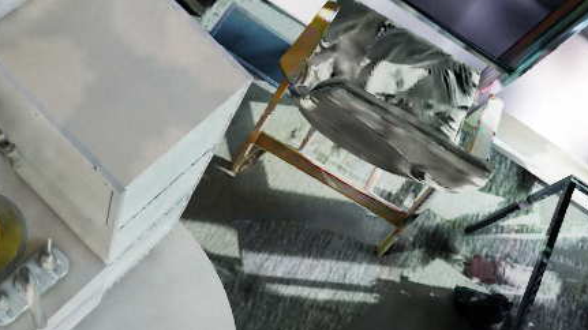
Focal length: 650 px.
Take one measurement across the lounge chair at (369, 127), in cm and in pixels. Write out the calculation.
True size ≈ 68.9 cm
Endpoints: (283, 78), (476, 190)
Size in the image = √((476 - 283)² + (190 - 78)²) = 223 px
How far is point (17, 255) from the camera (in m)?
1.130
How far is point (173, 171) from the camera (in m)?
1.011
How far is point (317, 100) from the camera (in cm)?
180.8
